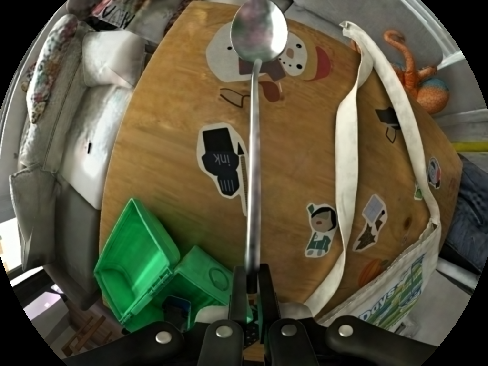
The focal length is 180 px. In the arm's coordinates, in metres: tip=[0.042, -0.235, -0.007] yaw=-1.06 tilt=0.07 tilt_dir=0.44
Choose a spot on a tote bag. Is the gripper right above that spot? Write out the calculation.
Tote bag: at (394, 299)
Spot straight below the gripper: (247, 227)
Gap right in the image ≈ 0.271 m
Gap up in the image ≈ -0.171 m
Image right, in the arm's axes = (cos(yaw), sin(yaw)) = (cos(-1.06), sin(-1.06)) = (0.489, -0.872)
Image up, in the arm's axes = (-sin(yaw), cos(yaw)) = (0.872, 0.489)
Move = gap right · image right + gap up · image up = 0.271 · (0.489, -0.872) + (-0.171) · (0.872, 0.489) = (-0.017, -0.320) m
New position = tip + move = (0.042, -0.235) + (-0.017, -0.320) = (0.025, -0.555) m
Distance to move = √((-0.017)² + (-0.320)²) = 0.320 m
Lined up (within 0.02 m)? 0.320 ≥ 0.02, so no
